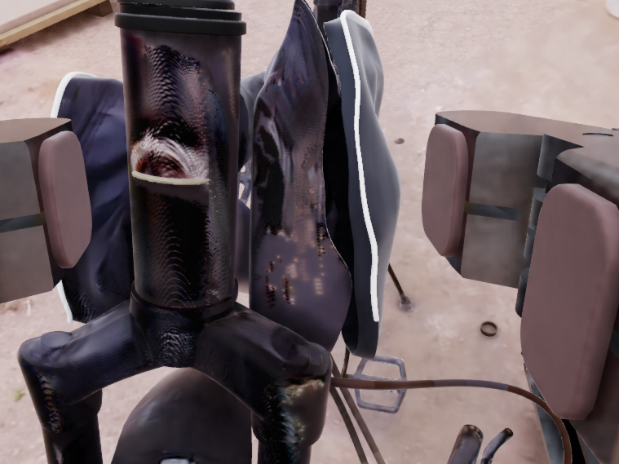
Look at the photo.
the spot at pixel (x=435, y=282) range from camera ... 1256 mm
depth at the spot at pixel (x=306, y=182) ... 243 mm
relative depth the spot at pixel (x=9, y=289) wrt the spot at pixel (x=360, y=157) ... -119 mm
